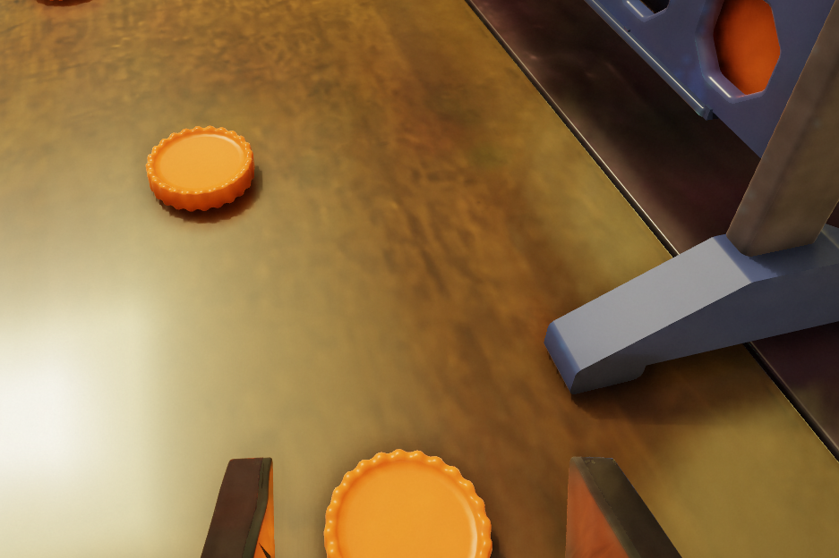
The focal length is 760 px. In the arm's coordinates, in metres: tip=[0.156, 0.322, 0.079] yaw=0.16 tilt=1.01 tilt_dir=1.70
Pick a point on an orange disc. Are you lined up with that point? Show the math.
Orange disc: pixel (406, 506)
Going straight down, the gripper lands at: (405, 552)
Offset right in the image ≈ 0.000 m
Offset up in the image ≈ 0.008 m
Image right, in the arm's axes = (cos(yaw), sin(yaw)) = (cos(0.16), sin(0.16)) = (0.987, 0.159)
Image up, in the arm's axes = (-sin(yaw), cos(yaw)) = (-0.159, 0.987)
Move = offset right * image right + offset up * image up = 0.000 * (0.987, 0.159) + 0.008 * (-0.159, 0.987) = (-0.001, 0.008) m
Goal = tip + move = (0.156, 0.322) + (-0.001, 0.008) = (0.155, 0.330) m
Distance to move = sqrt((-0.001)^2 + 0.008^2) = 0.008 m
Lined up (within 0.02 m)? 0.008 < 0.02, so yes
